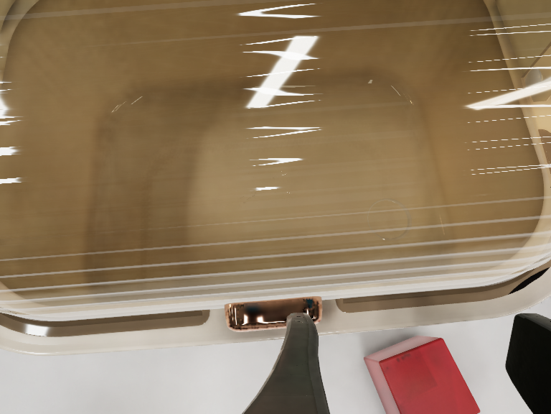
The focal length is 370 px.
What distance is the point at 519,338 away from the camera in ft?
0.369

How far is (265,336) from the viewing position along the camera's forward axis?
175 mm

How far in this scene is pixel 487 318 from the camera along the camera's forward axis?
0.177 m

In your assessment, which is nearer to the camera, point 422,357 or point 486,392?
point 422,357

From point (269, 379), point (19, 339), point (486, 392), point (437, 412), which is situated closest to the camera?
point (269, 379)

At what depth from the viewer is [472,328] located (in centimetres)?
30.6

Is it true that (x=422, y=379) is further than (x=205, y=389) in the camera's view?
No

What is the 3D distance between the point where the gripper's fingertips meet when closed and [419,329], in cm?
21.2

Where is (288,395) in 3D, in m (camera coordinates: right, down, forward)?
(0.002, 0.036, 0.071)

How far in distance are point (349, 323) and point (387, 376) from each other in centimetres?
9.9

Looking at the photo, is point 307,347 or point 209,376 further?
point 209,376

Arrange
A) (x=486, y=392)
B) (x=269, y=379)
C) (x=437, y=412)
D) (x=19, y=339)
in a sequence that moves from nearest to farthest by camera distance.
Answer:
1. (x=269, y=379)
2. (x=19, y=339)
3. (x=437, y=412)
4. (x=486, y=392)

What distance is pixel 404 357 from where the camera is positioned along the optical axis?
25.2 centimetres

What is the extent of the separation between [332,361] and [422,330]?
0.078m

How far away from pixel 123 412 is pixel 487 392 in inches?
11.08

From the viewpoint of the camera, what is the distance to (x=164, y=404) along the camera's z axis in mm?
290

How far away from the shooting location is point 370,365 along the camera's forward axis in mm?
280

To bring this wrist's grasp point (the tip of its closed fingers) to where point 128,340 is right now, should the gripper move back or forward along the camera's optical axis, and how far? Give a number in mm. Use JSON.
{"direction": "forward", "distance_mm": 60}

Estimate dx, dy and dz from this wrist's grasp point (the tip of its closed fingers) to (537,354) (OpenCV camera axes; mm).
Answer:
(32, 1, -11)

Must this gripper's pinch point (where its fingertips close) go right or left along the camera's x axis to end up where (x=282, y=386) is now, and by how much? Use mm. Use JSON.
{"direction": "left", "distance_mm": 41}

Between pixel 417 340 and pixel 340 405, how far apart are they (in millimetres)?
78

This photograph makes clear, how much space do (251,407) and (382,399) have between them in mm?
256

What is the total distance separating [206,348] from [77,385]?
0.104 meters

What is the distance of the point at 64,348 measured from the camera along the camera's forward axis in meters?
0.174

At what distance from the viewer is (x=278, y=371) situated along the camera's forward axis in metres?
0.080

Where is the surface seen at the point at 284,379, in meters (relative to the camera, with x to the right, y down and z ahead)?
(0.002, 0.035, 0.077)

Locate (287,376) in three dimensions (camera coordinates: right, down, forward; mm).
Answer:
(2, 35, 78)
